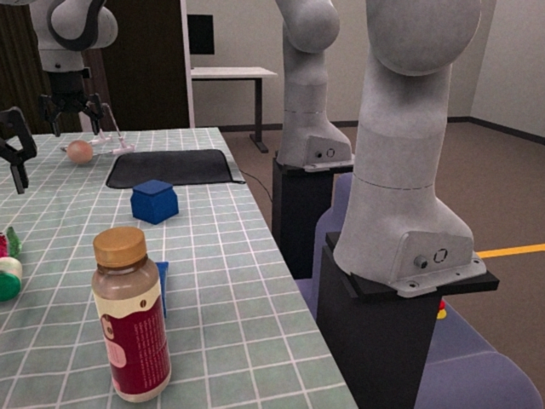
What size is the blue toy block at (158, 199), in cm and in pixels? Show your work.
Physical span ≈ 8.8 cm
Edges: (132, 210), (175, 193)
Span in pixels = √((175 − 132)² + (210 − 193)²) = 46 px
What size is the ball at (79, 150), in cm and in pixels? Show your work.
Physical span ≈ 6.1 cm
Edges: (79, 139), (79, 163)
Span in pixels = 163 − 139 = 24 px
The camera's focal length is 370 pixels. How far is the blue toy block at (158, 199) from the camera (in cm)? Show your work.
Depth = focal length × physical span ÷ span in pixels = 370 × 8.8 ÷ 46 = 70.8 cm
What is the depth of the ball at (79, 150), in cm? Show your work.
Depth = focal length × physical span ÷ span in pixels = 370 × 6.1 ÷ 24 = 94.0 cm
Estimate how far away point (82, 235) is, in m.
0.649
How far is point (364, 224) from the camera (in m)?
0.514
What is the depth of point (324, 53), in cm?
94.0
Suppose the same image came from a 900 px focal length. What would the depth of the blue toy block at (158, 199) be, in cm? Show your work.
Depth = focal length × physical span ÷ span in pixels = 900 × 8.8 ÷ 46 = 172.2 cm
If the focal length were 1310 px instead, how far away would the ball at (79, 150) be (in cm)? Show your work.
Depth = focal length × physical span ÷ span in pixels = 1310 × 6.1 ÷ 24 = 333.0 cm
